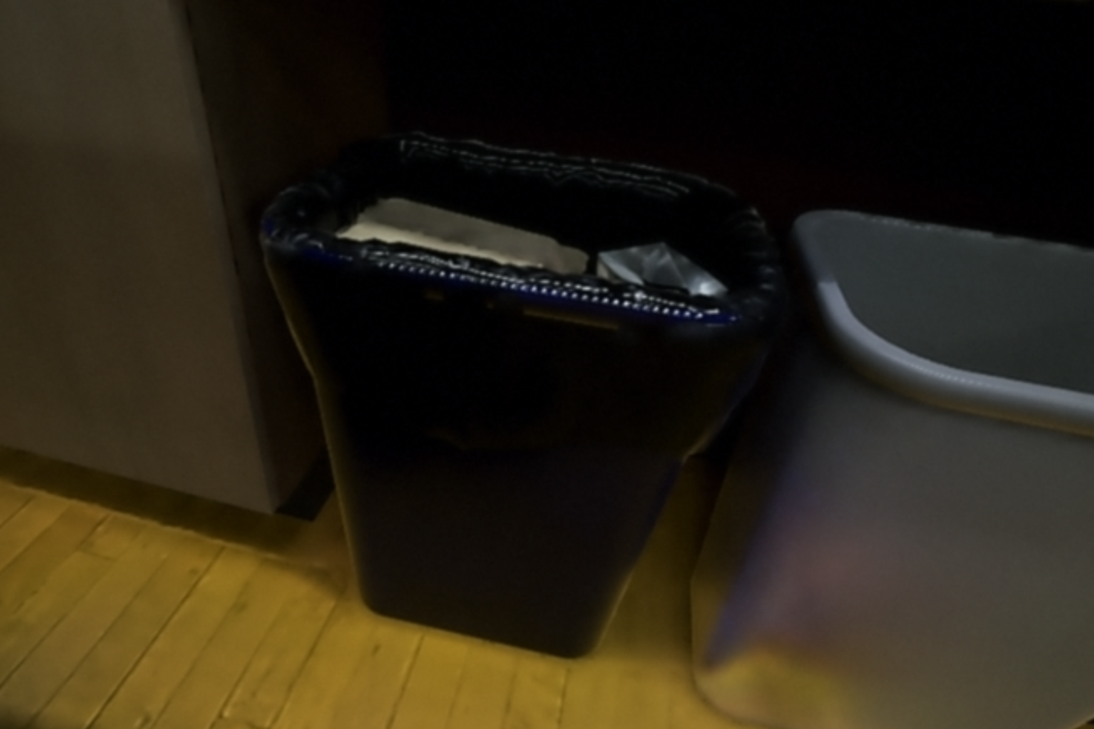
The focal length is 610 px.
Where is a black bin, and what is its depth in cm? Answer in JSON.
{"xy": [479, 385], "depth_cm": 46.4}
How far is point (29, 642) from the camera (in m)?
0.689
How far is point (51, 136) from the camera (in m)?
0.503
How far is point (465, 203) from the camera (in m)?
0.643
